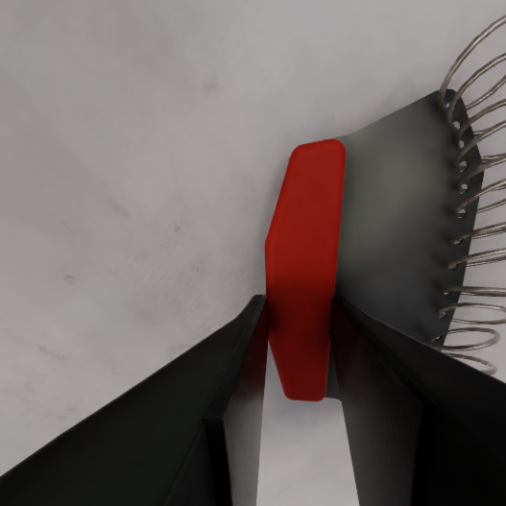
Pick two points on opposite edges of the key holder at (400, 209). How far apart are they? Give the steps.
Actual span ≈ 10.1 cm
Opposite edges: (364, 126), (499, 339)
Apparent span = √((499 − 364)² + (339 − 126)²) = 252 px
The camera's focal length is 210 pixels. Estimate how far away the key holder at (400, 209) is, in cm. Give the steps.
Depth = focal length × actual span ÷ apparent span = 210 × 10.1 ÷ 252 = 8.4 cm
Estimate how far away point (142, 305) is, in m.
0.129
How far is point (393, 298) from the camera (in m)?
0.095
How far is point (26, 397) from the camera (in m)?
0.152
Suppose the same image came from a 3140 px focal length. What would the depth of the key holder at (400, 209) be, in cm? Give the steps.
Depth = focal length × actual span ÷ apparent span = 3140 × 10.1 ÷ 252 = 125.8 cm
